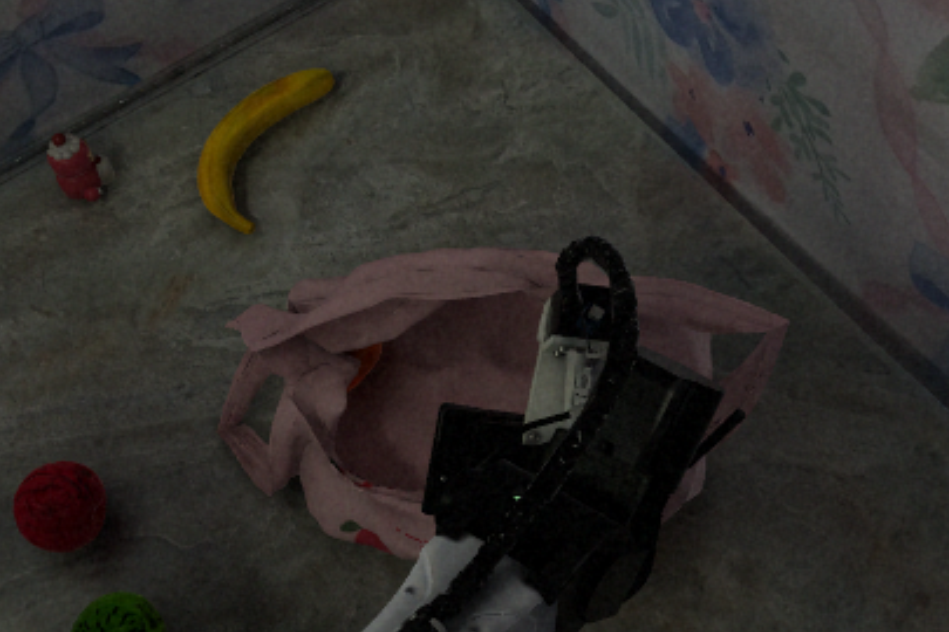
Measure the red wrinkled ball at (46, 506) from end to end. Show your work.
True size ≈ 6.4 cm
Opposite edges: (14, 506), (105, 506)
Size in pixels = 105 - 14 = 91 px
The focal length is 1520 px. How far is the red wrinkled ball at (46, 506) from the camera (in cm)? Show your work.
Distance from the camera = focal length · true size / size in pixels = 1520 · 6.4 / 91 = 106.9 cm
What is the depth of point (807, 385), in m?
1.097
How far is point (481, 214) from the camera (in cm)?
123.3
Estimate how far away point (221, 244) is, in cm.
125.6
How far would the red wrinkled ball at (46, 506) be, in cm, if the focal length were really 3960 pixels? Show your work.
Distance from the camera = focal length · true size / size in pixels = 3960 · 6.4 / 91 = 278.5 cm
